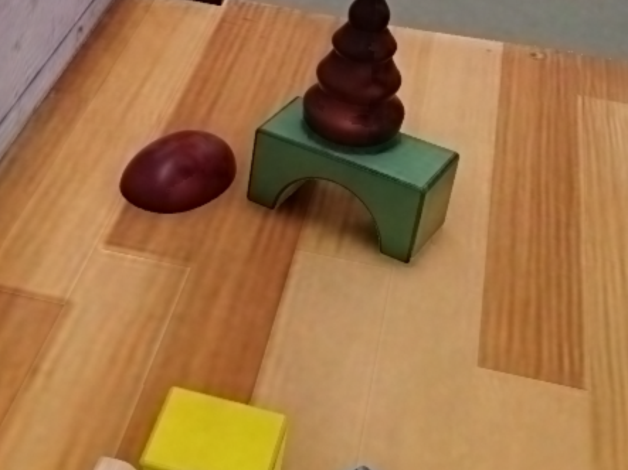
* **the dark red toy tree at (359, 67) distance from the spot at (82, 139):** 0.111m
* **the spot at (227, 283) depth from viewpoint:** 0.417m
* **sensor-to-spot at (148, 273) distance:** 0.415m
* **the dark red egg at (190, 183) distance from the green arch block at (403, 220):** 0.071m
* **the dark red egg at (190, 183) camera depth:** 0.445m
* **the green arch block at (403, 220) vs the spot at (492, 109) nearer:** the green arch block at (403, 220)
